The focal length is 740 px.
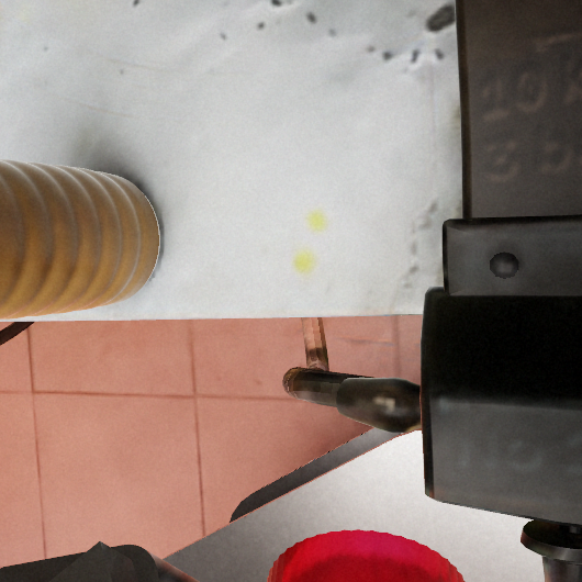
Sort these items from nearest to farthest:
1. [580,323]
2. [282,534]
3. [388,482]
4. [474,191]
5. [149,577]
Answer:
[149,577]
[580,323]
[474,191]
[388,482]
[282,534]

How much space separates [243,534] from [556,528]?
34.7 centimetres

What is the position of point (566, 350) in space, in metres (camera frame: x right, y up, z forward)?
(0.096, -0.021, 0.263)

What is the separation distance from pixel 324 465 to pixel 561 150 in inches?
20.65

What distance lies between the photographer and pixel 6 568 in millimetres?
92

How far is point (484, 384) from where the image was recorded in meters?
0.267

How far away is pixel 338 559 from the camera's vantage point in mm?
99

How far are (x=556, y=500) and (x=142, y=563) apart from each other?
0.208 meters

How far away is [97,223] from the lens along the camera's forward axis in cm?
34.9

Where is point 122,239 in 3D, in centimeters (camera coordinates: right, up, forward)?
(-8.4, 2.5, 36.7)

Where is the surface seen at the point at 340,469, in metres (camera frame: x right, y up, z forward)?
(0.036, -0.131, 0.546)

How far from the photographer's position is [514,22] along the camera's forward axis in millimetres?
277

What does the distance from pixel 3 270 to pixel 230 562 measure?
14.71 inches

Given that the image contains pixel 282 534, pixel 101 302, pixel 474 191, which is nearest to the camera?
pixel 474 191

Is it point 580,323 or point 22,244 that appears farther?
point 22,244

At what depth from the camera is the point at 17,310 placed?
32.4cm

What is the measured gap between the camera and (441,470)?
0.890ft

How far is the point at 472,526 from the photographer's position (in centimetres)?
51.2

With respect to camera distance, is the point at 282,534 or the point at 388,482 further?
the point at 282,534

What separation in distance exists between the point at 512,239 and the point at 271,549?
379mm

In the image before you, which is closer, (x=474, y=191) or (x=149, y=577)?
(x=149, y=577)

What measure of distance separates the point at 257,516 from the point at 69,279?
307mm

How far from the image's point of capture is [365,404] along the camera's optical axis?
1.051ft
